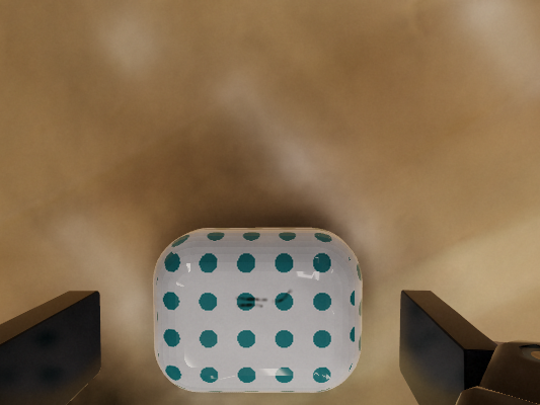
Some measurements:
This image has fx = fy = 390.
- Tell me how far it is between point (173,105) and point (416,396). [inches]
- Close to 4 inches.
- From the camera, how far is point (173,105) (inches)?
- Estimated at 5 inches.
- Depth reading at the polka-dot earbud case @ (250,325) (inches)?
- Approximately 4 inches.
